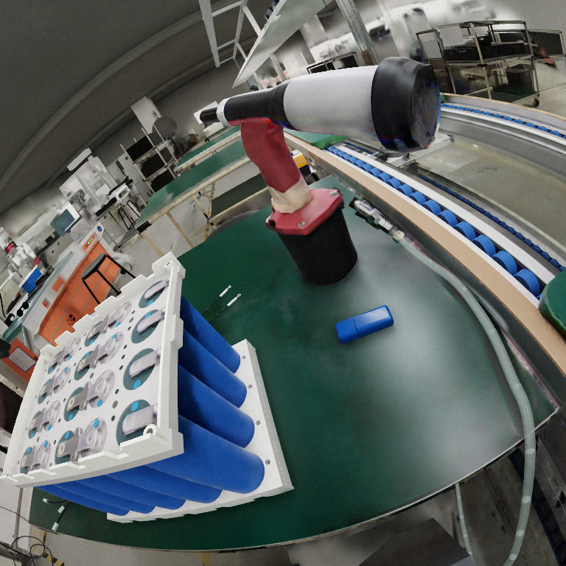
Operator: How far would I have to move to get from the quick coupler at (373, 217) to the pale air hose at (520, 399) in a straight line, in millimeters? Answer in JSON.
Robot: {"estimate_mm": 248}
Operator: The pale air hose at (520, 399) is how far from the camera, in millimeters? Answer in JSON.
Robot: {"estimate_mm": 145}
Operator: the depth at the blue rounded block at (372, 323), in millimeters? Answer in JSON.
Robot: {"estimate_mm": 270}
